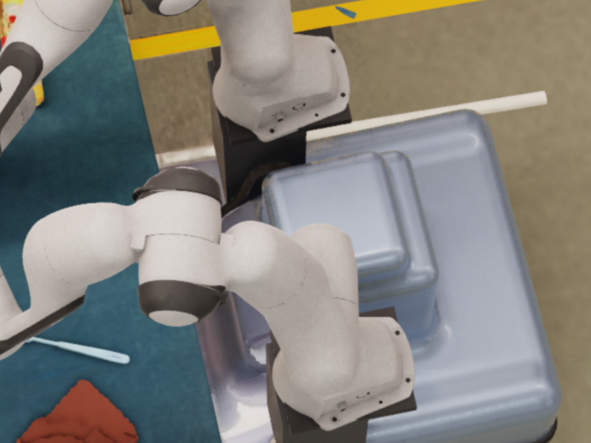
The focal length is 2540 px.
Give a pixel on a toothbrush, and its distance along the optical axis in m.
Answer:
[115, 359], 4.030 m

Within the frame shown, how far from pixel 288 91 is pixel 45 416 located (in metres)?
0.648

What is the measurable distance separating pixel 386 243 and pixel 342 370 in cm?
49.1

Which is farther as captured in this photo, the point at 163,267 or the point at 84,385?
the point at 84,385

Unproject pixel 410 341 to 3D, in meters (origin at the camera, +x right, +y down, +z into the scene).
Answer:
(0.199, 0.209, 4.410)

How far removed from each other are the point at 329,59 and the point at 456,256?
52.9 cm

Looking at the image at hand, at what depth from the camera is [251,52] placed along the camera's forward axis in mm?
3791

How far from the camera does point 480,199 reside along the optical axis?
14.841 ft

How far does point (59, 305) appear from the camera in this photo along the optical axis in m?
3.533

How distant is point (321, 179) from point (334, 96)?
0.140m

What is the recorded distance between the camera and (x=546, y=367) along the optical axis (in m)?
4.424

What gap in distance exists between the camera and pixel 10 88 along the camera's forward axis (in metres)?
3.634

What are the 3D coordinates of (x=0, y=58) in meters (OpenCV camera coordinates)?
(-0.421, -0.233, 3.619)

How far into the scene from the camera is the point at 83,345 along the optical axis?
404.4 centimetres

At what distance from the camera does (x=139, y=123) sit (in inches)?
164.36

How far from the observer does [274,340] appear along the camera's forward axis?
4.031 m

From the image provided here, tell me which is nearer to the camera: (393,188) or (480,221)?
(393,188)

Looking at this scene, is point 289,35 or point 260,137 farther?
point 260,137
